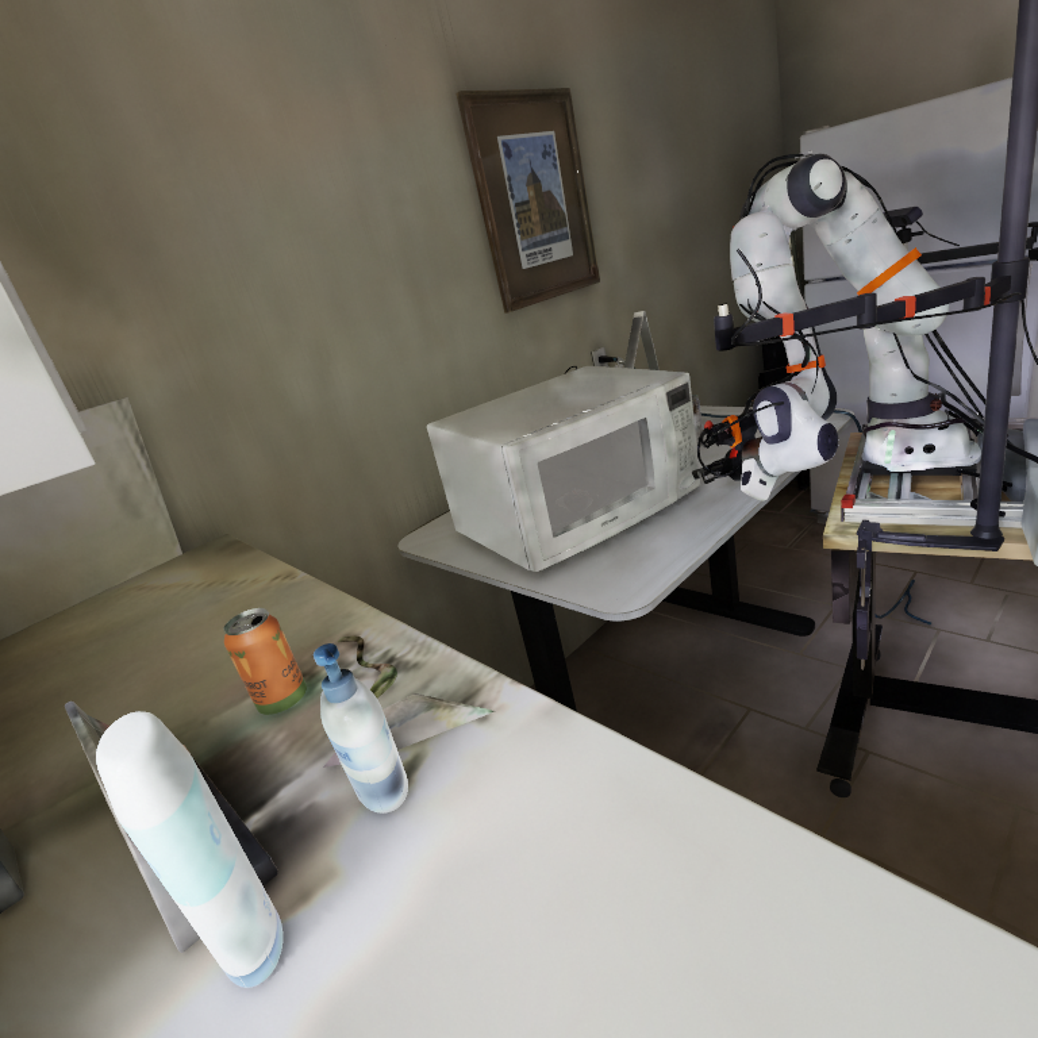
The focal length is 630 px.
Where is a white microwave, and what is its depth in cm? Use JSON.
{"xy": [598, 456], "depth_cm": 136.2}
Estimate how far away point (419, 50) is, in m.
1.592
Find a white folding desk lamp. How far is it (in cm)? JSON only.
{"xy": [637, 326], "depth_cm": 199.3}
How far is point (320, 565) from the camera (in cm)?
162.4
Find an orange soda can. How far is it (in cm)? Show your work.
Location: (264, 673)
Opposite edges: (240, 612), (288, 708)
Size in pixels = √((288 − 240)² + (708 − 612)²) = 107 px
Real size ≈ 13.5 cm
Depth = focal length × real size ÷ size in pixels = 630 × 13.5 ÷ 107 = 79.5 cm
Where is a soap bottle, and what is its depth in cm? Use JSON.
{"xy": [346, 708], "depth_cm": 57.4}
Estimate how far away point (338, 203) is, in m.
1.494
